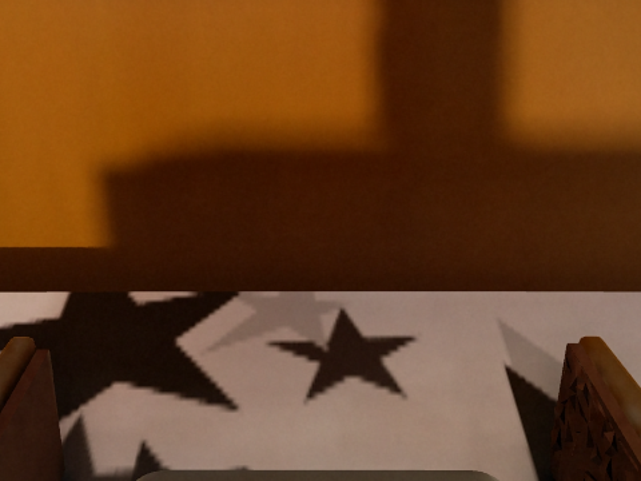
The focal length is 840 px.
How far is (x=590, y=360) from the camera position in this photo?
0.133 meters

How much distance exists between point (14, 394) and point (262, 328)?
0.065 meters

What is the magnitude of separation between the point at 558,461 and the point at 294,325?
2.46 inches

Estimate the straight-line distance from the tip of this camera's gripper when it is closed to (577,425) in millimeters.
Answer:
44

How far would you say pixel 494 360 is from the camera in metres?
0.172

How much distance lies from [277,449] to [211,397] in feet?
0.061

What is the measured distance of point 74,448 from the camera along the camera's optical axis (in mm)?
150

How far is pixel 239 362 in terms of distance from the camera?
0.170 meters

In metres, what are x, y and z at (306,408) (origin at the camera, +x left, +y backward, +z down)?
(0.003, -0.160, 0.032)

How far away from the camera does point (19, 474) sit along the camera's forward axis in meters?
0.121

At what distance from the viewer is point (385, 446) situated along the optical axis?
0.152 meters

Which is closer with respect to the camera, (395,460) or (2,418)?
(2,418)

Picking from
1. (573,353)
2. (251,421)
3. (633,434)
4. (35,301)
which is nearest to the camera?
(633,434)

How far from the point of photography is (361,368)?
0.169 metres

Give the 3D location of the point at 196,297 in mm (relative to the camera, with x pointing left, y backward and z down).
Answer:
(28, -188, 13)

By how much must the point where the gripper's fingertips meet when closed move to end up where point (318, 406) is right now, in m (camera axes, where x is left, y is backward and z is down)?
(-0.002, -0.017, 0.003)

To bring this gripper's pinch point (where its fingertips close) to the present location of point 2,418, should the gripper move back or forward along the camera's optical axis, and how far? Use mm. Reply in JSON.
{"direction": "back", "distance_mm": 25}

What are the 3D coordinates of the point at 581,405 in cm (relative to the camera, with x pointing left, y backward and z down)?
(-4.0, -13.0, 2.6)

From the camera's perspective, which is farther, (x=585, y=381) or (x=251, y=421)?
(x=251, y=421)

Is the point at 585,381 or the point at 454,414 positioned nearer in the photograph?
the point at 585,381

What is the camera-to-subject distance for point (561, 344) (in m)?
0.177

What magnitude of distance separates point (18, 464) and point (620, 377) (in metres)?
0.090

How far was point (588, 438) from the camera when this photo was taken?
0.417 ft

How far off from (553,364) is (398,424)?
0.037m

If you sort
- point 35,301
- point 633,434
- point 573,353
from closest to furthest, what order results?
1. point 633,434
2. point 573,353
3. point 35,301

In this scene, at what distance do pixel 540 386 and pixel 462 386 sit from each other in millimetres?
15

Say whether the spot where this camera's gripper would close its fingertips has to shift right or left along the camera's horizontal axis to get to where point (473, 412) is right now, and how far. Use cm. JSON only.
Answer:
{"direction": "right", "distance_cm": 3.1}
